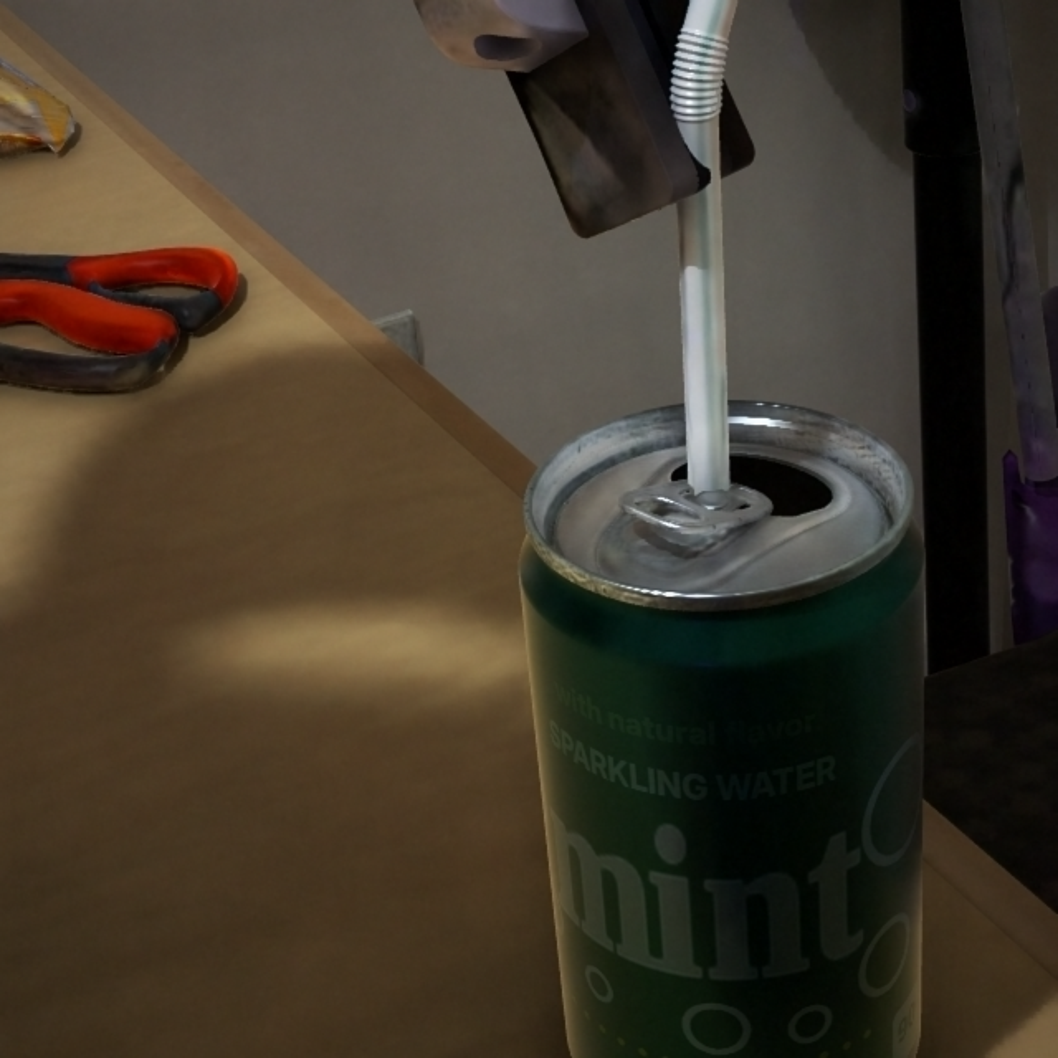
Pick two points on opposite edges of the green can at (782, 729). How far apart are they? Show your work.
Actual size ≈ 5.5 cm
Edges: (534, 729), (924, 729)
Size in the image = 924 - 534 = 390 px
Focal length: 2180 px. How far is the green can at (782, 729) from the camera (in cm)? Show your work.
Distance = focal length × actual size / size in the image = 2180 × 5.5 / 390 = 30.7 cm
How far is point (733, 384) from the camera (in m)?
1.414
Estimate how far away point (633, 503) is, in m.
0.294
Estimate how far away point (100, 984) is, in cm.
38.3
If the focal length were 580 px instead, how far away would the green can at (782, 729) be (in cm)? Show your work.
Distance = focal length × actual size / size in the image = 580 × 5.5 / 390 = 8.2 cm
